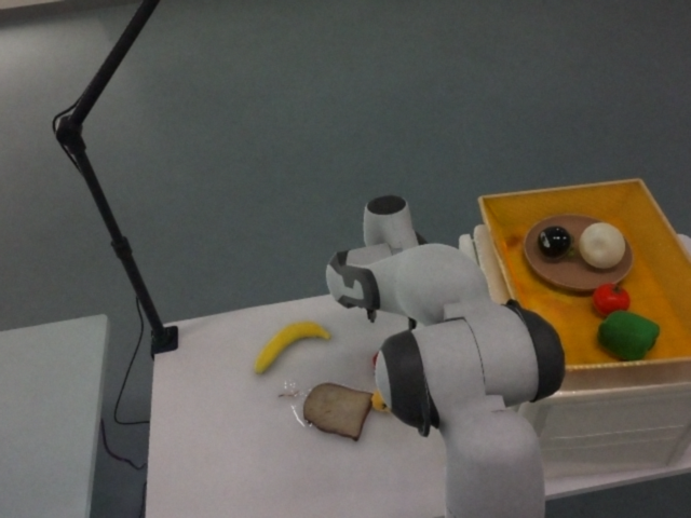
For the glossy black round fruit at <547, 244> versus the yellow banana at <314, 328>, closer to the camera is the glossy black round fruit.
The camera is separated from the green vegetable at <632, 336> by 105 cm.
In camera coordinates, the bread slice at <346, 417> has a depth of 140 cm.
The depth of the red tomato at <607, 302> is 111 cm.
The depth of the spot at <123, 377> is 244 cm.
Along the camera's viewing axis, the spot at <683, 230> is 276 cm out.
